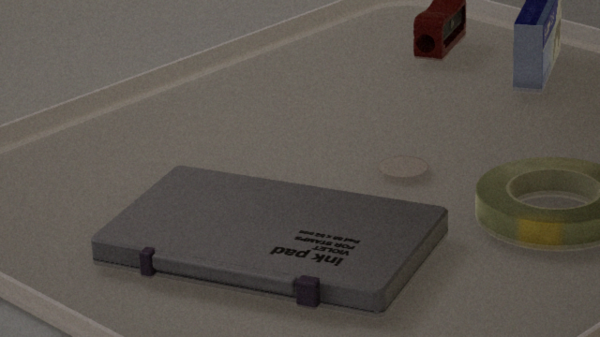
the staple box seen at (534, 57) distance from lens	24.9 in.
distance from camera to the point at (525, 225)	20.3 in.
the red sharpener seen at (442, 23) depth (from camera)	26.2 in.
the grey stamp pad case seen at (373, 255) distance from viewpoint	19.6 in.
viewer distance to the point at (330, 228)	20.3 in.
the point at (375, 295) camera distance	18.8 in.
